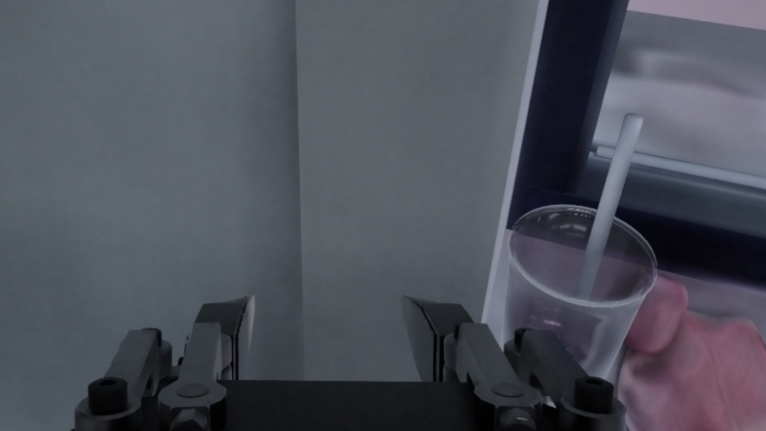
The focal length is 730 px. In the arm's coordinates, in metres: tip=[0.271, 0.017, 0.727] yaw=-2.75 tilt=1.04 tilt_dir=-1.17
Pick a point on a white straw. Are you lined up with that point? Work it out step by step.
White straw: at (599, 226)
Going straight down, the gripper lands: below the picture
Gap right in the picture ≈ 0.186 m
Gap up in the picture ≈ 0.200 m
Picture right, in the arm's axes = (cos(yaw), sin(yaw)) = (cos(-2.75), sin(-2.75)) = (-0.924, -0.382)
Picture up, in the arm's axes = (-sin(yaw), cos(yaw)) = (0.382, -0.924)
Move = gap right * picture right + gap up * picture up = 0.186 * (-0.924, -0.382) + 0.200 * (0.382, -0.924) = (-0.095, -0.256) m
New position = tip + move = (0.271, 0.017) + (-0.095, -0.256) = (0.176, -0.239) m
Length of the move = sqrt((-0.095)^2 + (-0.256)^2) = 0.273 m
Lined up (within 0.02 m)? 0.273 >= 0.02, so no
